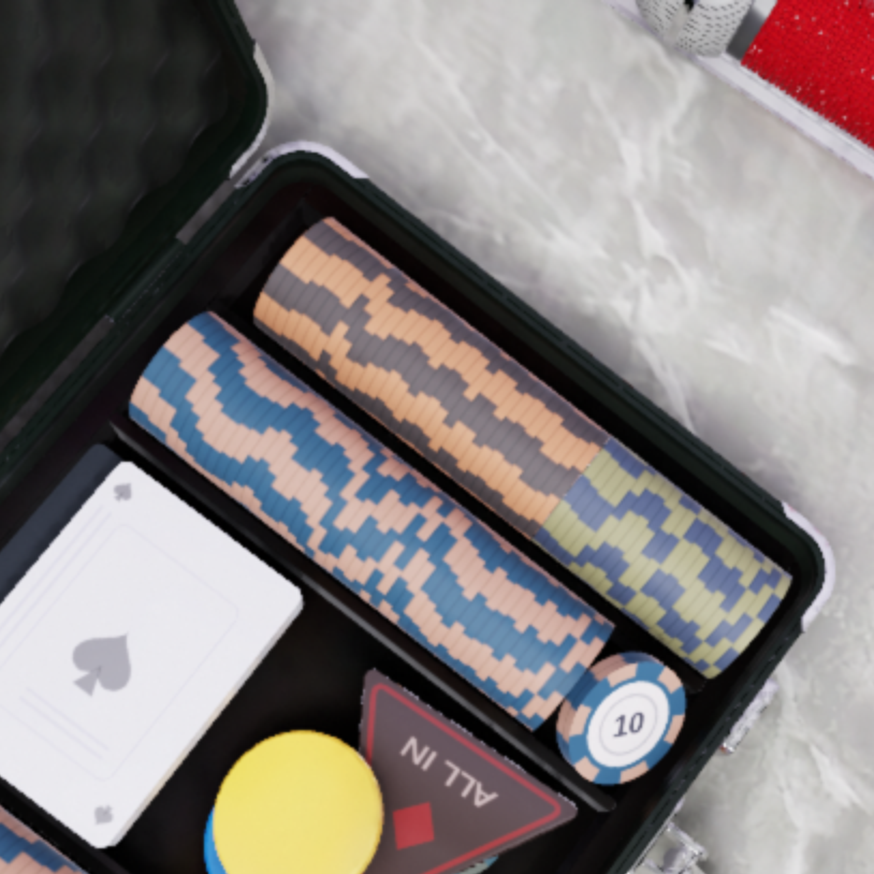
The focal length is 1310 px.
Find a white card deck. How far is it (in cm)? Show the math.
Position in the image: (142, 574)
Edge pixels: (9, 783), (214, 524)
Size in the image = sqrt((214 - 9)^2 + (783 - 524)^2) = 330 px
Physical size: about 8.9 cm
Distance from the camera = focal length * physical size / size in the image = 1310 * 8.9 / 330 = 35.3 cm
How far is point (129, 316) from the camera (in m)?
0.368
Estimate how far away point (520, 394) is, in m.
0.373
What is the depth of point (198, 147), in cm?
37.6
